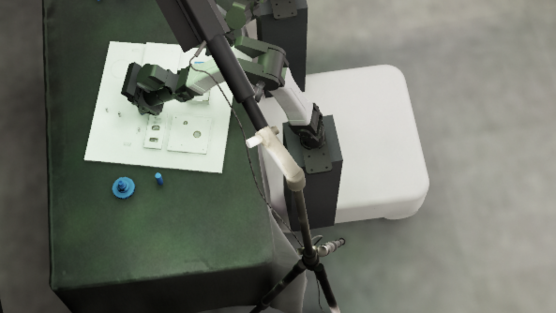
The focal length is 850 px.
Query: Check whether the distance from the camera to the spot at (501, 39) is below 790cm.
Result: yes
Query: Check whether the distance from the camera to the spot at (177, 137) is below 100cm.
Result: no
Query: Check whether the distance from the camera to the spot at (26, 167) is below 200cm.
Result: no
